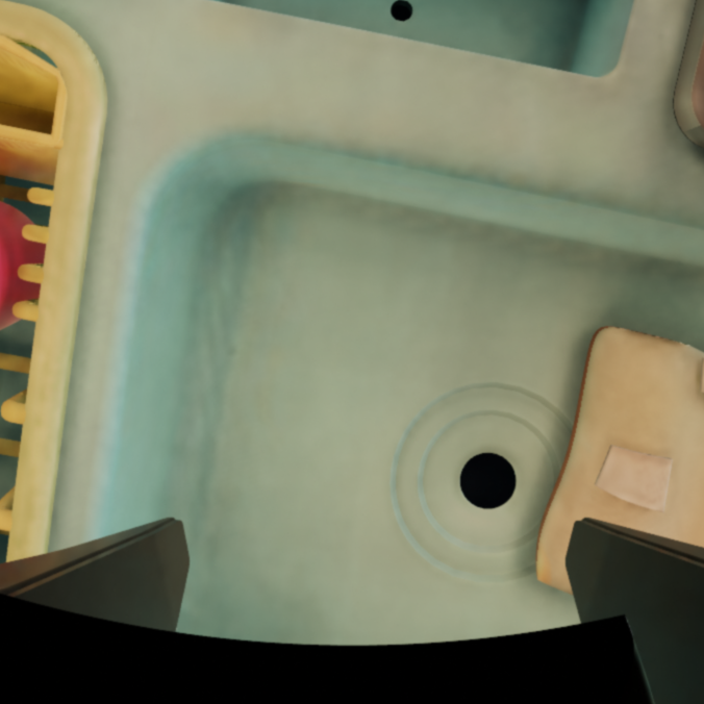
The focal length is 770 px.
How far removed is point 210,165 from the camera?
184 mm

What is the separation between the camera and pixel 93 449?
6.91 inches

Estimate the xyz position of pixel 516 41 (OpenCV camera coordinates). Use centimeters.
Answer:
(4.3, -8.1, 20.0)

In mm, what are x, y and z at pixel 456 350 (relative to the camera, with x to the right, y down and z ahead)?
(32, 0, 232)

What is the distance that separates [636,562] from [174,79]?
13.0cm

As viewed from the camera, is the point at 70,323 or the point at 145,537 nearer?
the point at 145,537

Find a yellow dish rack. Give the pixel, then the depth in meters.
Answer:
[38, 106], 0.194 meters

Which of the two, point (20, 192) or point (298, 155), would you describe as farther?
point (20, 192)

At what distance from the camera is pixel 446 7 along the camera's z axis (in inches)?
7.82

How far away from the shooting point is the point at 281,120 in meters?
0.166

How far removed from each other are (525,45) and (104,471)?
0.150 meters

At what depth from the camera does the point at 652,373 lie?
0.215 metres

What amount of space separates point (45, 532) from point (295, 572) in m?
0.089

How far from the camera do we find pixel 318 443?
236 millimetres

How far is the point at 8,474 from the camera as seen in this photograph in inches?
9.09

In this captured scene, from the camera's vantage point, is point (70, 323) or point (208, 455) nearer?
point (70, 323)

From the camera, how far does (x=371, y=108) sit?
0.166 m

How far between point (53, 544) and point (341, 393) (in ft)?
0.301
